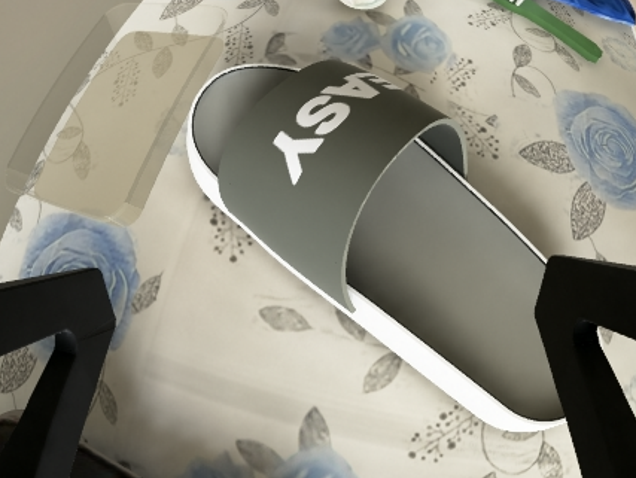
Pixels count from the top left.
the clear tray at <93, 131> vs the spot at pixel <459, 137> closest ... spot at pixel <459, 137>
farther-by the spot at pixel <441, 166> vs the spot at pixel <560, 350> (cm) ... 15.1
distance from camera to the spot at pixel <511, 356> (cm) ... 18.2
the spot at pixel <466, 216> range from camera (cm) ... 20.5
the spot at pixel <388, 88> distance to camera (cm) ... 17.1
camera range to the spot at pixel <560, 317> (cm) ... 6.2
